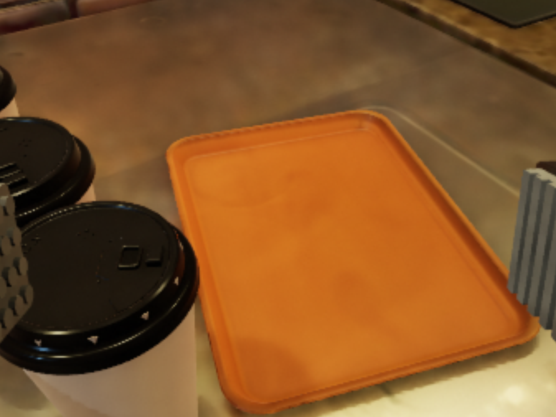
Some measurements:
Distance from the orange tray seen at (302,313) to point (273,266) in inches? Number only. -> 2.1
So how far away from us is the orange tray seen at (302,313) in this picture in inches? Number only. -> 15.5
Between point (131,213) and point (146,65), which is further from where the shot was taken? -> point (146,65)
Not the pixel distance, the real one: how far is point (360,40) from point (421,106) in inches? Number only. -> 7.0
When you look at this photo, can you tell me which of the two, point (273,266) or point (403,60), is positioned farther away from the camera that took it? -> point (403,60)
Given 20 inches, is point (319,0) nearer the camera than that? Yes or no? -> no
